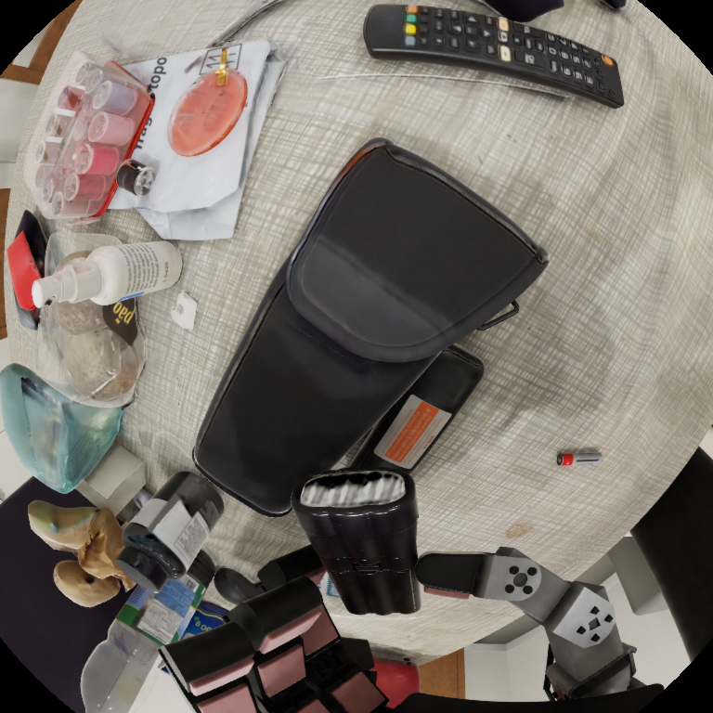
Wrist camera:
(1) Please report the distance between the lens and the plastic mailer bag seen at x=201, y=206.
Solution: Approximately 16.8 centimetres
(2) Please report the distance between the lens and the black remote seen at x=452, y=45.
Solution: Approximately 10.9 centimetres
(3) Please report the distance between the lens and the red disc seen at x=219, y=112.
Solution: Approximately 14.2 centimetres
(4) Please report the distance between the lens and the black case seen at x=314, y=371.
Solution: Approximately 13.4 centimetres
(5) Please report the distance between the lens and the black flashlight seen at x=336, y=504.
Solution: Approximately 10.4 centimetres
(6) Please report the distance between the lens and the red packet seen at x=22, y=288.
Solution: Approximately 17.1 centimetres
